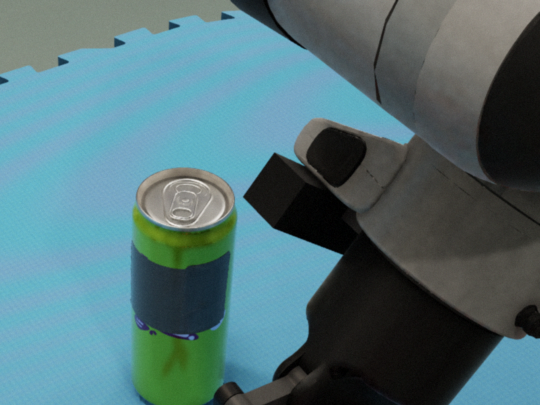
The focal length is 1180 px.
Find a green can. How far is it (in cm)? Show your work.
Position in the image: (189, 345)
Edge pixels: (131, 287), (231, 290)
Size in pixels = √((231 - 131)² + (290 - 287)²) = 100 px
Physical size ≈ 5.7 cm
Distance = focal length · physical size / size in pixels = 1180 · 5.7 / 100 = 67.3 cm
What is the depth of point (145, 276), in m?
0.647
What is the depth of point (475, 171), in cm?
39.6
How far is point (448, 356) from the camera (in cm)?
47.9
